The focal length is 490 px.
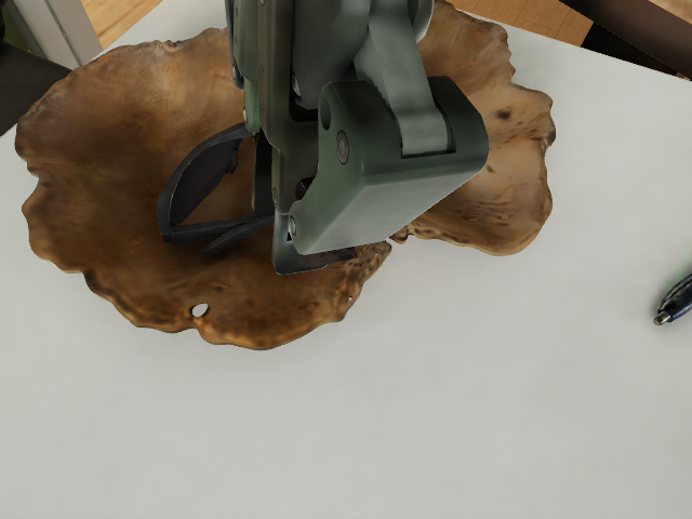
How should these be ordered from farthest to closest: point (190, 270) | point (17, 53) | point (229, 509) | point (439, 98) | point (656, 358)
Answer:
point (17, 53), point (656, 358), point (190, 270), point (229, 509), point (439, 98)

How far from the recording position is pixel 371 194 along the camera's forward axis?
0.301 feet

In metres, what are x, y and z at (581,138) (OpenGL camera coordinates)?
(0.164, 0.085, -0.350)

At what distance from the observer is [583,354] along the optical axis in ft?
0.89

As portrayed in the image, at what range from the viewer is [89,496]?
0.733ft

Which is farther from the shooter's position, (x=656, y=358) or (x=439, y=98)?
(x=656, y=358)

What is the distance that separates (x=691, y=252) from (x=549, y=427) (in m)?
0.15

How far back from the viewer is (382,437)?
243mm

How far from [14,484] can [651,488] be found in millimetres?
303

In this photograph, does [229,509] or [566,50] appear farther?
[566,50]

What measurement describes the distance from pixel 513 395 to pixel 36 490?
0.24 meters

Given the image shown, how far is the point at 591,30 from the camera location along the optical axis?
0.53 m

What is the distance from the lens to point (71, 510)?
0.722ft

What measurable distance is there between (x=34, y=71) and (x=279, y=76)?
2.412ft

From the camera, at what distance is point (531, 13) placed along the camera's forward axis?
159.8cm

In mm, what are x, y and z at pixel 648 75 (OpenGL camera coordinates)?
(231, 142, -387)

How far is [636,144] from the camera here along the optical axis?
0.35 m
